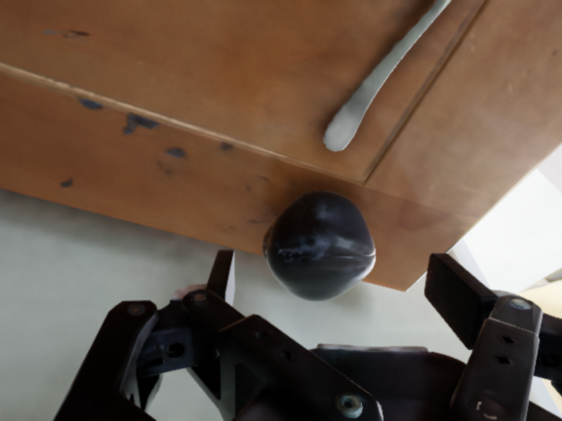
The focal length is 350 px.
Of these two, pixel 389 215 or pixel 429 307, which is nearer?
pixel 389 215

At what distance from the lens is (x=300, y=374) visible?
0.075 m

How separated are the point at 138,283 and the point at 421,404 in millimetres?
206

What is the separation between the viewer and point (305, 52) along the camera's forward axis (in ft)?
0.509

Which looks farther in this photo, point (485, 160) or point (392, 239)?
point (392, 239)

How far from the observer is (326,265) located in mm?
165

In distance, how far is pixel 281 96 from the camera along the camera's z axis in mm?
168

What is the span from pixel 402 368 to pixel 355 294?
0.225m

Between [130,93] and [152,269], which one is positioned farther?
[152,269]

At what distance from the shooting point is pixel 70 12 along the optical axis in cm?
14.1

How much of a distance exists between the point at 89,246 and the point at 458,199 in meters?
0.247

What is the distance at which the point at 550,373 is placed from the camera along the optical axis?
0.111 meters

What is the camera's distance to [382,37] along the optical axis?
0.152 metres

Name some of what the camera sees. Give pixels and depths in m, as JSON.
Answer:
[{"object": "metal utensil", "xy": [349, 122], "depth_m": 0.173}]

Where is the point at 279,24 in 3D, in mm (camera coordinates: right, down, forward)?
(-1, -79, 148)

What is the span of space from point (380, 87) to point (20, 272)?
0.780 feet

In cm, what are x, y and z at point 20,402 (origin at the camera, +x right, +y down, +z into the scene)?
(-13.1, 9.7, 16.5)

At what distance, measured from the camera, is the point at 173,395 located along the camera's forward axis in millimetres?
195
